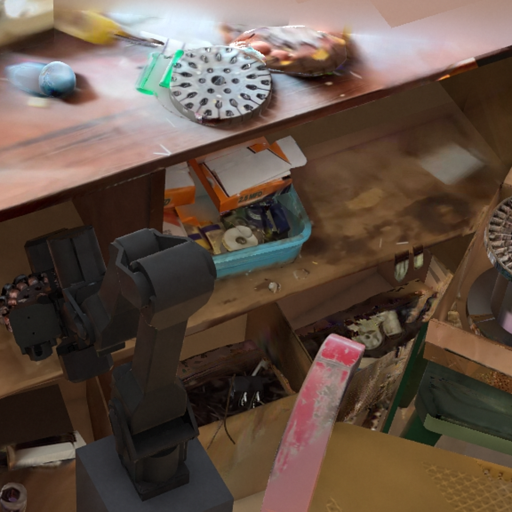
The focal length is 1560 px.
the slotted grey disc near (222, 108) distance from lens: 1.82 m
the slotted grey disc near (222, 108) - width: 0.12 m
